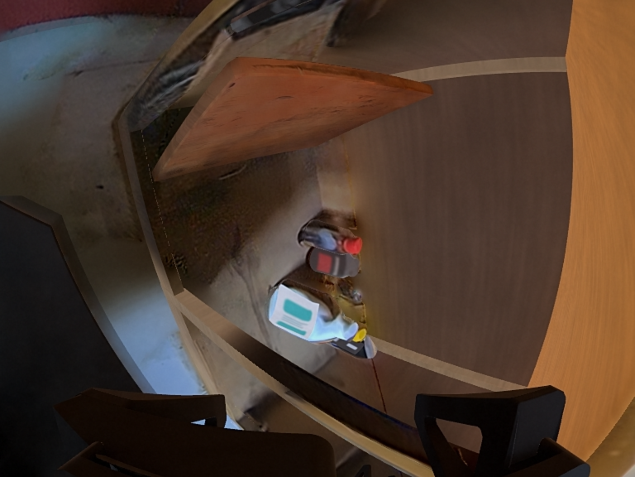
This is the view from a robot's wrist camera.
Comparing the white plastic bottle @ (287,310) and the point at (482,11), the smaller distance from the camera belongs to the point at (482,11).
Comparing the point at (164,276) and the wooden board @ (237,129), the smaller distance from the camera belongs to the wooden board @ (237,129).
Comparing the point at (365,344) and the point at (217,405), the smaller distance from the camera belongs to the point at (217,405).
